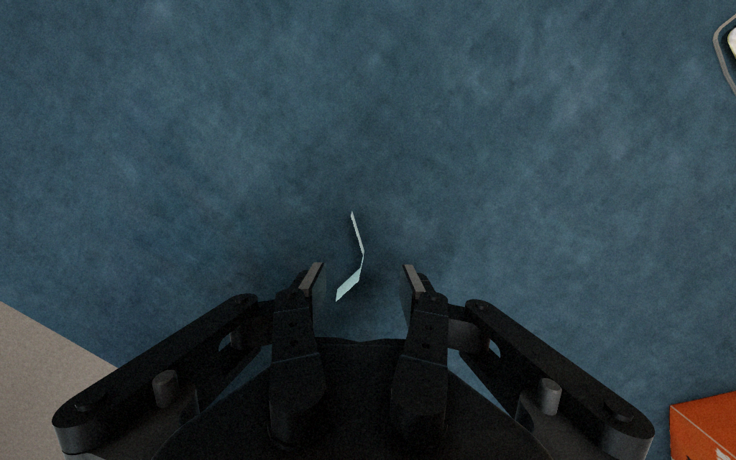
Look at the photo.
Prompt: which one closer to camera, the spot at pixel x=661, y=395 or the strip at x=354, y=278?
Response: strip at x=354, y=278

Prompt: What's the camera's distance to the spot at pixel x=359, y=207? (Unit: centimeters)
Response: 19.1

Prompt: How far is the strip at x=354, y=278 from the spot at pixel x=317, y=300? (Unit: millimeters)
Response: 67

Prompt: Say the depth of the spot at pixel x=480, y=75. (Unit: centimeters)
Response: 16.8

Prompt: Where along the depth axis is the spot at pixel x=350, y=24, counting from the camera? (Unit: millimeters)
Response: 161

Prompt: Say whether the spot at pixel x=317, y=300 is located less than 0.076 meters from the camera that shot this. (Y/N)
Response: N.

